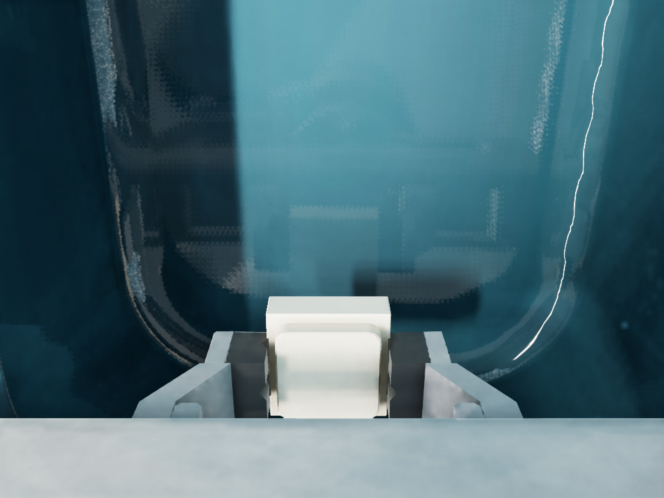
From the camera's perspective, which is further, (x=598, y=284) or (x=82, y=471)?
(x=598, y=284)

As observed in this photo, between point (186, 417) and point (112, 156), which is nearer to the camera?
point (186, 417)

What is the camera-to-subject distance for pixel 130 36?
17.5 cm

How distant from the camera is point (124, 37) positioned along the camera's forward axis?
0.574 ft

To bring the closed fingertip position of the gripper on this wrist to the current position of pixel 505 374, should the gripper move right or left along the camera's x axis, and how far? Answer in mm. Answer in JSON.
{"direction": "right", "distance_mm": 57}

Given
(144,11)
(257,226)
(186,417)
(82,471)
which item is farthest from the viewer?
(257,226)

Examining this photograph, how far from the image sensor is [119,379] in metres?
0.19

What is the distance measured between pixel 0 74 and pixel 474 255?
135 mm

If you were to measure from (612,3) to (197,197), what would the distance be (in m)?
0.12

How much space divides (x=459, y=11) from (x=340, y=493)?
126 millimetres

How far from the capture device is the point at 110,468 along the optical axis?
0.11 m

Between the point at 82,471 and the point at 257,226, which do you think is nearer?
the point at 82,471

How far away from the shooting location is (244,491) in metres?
0.11

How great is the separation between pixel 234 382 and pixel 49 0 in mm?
102

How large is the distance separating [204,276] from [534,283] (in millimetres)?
103

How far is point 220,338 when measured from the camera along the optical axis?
16.5 centimetres

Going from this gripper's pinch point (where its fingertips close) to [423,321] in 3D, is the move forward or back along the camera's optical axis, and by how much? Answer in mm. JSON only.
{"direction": "forward", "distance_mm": 32}

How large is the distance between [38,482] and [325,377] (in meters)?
0.07

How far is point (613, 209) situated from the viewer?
17.8 centimetres

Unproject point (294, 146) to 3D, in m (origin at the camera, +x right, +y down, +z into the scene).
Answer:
(-0.011, -0.029, 0.186)

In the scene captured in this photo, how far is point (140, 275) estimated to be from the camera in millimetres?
202

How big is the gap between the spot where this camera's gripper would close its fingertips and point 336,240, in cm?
3.7

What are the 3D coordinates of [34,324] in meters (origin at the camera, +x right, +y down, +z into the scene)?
(-0.072, 0.018, 0.156)

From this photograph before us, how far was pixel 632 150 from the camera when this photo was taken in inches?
6.64

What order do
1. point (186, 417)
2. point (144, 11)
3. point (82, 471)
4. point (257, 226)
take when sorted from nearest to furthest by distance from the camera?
point (82, 471)
point (186, 417)
point (144, 11)
point (257, 226)

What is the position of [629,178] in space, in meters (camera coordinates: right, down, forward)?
(0.078, -0.018, 0.170)

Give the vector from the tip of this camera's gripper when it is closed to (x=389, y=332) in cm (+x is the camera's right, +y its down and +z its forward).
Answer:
(1.6, -0.7, -1.1)
